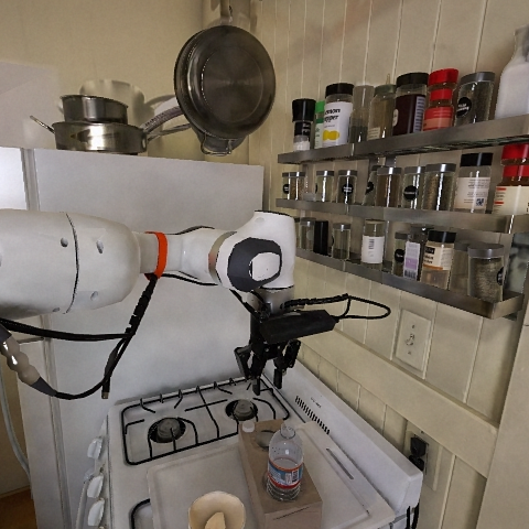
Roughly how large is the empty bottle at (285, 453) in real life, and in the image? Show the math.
Real size ≈ 13.3 cm
Edges: (284, 500), (287, 422)
Size in pixels = sqrt((287 - 284)^2 + (500 - 422)^2) = 78 px
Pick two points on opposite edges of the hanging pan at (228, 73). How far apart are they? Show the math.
Real size ≈ 24.0 cm
Edges: (181, 110), (264, 47)
Size in pixels = sqrt((264 - 181)^2 + (110 - 47)^2) = 104 px
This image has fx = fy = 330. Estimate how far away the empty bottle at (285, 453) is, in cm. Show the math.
Distance from the camera = focal length * real size / size in pixels = 330 * 13.3 / 78 = 56.3 cm
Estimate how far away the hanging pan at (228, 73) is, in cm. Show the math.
Distance from the camera = focal length * real size / size in pixels = 330 * 24.0 / 104 = 76.2 cm
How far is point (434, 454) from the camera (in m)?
0.663
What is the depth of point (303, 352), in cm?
107.2
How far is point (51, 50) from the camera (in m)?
1.377
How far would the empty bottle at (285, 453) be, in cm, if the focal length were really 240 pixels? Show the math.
Distance from the camera = focal length * real size / size in pixels = 240 * 13.3 / 78 = 40.9 cm
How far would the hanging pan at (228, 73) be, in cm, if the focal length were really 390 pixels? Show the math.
Distance from the camera = focal length * real size / size in pixels = 390 * 24.0 / 104 = 90.0 cm
